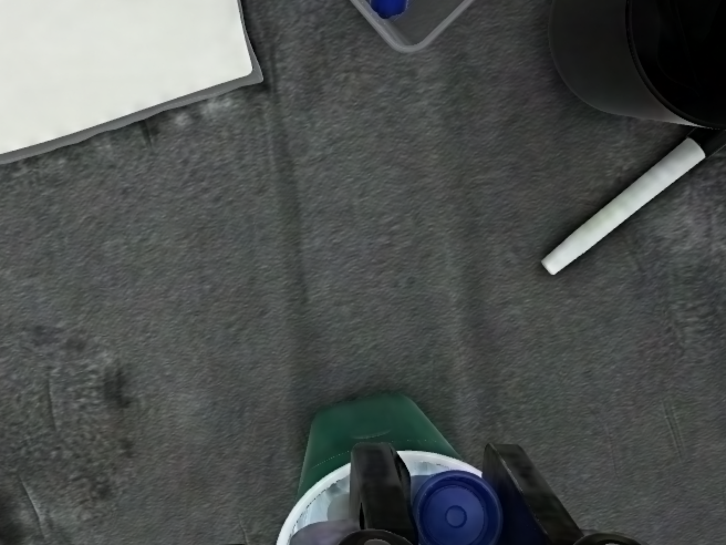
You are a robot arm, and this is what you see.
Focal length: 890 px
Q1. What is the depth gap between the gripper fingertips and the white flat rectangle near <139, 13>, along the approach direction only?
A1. 10.1 inches

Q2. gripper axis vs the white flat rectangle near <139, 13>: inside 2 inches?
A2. no

